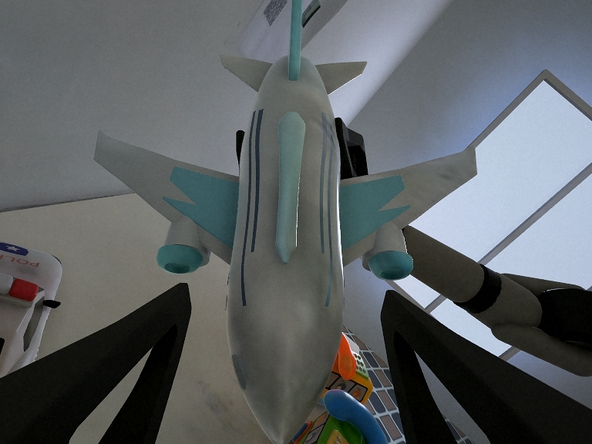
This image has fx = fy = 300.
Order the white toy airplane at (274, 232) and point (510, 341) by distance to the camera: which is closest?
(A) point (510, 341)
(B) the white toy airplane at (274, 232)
B
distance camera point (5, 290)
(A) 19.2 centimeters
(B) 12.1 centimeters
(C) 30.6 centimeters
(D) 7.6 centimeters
A
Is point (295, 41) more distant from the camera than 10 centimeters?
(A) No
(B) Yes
B
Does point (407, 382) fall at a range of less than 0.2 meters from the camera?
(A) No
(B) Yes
B
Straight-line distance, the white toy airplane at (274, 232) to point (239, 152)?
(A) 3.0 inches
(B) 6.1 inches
A
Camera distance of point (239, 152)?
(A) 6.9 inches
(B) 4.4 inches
A
